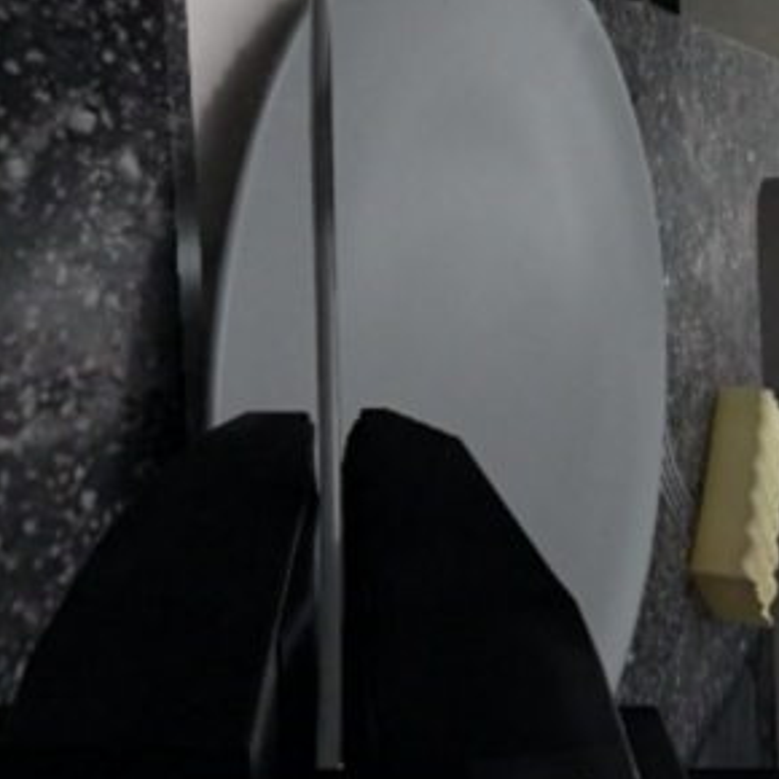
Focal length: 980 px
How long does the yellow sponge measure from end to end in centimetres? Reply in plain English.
11.7 cm end to end.
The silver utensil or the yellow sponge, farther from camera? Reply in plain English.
The farther one is the yellow sponge.
